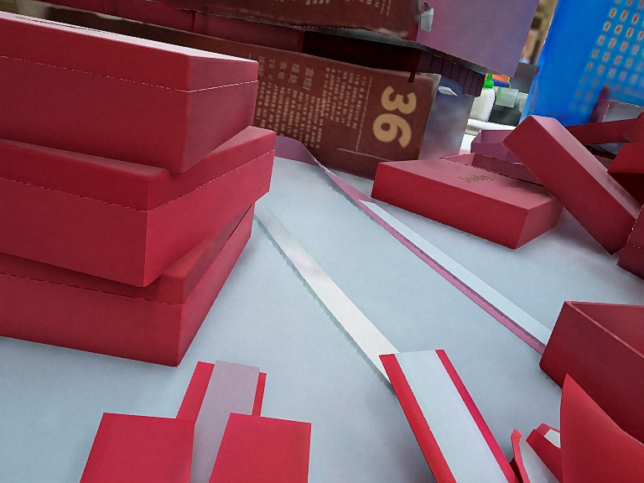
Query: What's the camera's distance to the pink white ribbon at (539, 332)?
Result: Around 15.2 cm.
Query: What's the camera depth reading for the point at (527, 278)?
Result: Around 20.3 cm.
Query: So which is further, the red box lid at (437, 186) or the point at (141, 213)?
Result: The red box lid at (437, 186).
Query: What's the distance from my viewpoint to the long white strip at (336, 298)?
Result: Around 14.8 cm.
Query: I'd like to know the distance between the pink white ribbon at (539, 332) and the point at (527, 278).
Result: Around 5.5 cm.
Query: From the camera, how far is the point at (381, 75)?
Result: Around 31.1 cm.
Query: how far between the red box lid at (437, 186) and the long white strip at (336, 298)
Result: Around 13.2 cm.
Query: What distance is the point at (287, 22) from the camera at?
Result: Around 31.8 cm.
